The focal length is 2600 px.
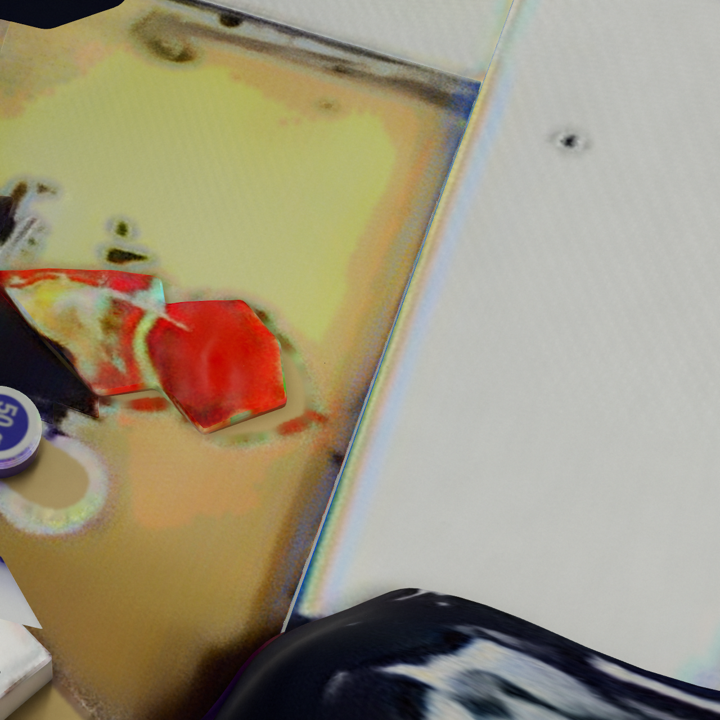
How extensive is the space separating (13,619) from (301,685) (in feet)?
0.644

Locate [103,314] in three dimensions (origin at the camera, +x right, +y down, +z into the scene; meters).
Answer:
(-0.188, -0.033, 1.911)

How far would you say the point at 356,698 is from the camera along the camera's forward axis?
166.8 centimetres

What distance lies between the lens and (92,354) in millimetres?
1898

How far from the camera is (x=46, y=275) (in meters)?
1.928

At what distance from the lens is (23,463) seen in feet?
6.082

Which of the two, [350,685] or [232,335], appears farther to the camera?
[232,335]

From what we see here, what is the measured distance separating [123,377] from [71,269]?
0.325 ft

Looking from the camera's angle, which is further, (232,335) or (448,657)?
(232,335)

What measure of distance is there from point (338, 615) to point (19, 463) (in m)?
0.252

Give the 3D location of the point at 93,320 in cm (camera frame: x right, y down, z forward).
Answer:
(-19.5, -2.9, 190.6)

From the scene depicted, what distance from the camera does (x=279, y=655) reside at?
1.761 meters

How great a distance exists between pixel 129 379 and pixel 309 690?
318mm

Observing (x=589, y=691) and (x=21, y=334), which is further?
(x=21, y=334)

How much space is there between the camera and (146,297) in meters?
1.928

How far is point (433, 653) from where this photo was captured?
5.585 ft

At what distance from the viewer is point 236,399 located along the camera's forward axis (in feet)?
6.208
